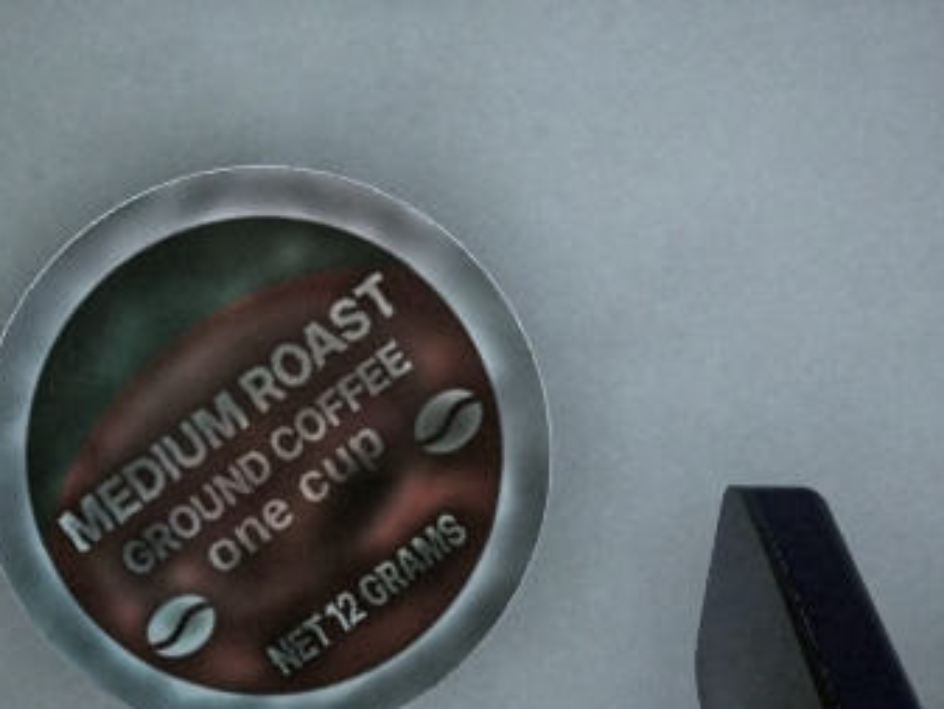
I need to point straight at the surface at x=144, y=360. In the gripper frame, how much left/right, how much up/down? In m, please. 0.013 meters left; 0.013 meters up
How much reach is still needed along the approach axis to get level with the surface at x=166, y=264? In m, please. approximately 0.010 meters
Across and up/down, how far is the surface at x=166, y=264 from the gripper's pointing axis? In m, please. 0.011 meters left; 0.020 meters up
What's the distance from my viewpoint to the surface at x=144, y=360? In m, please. approximately 0.137 meters
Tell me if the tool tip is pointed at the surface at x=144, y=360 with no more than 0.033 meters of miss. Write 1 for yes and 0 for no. 1
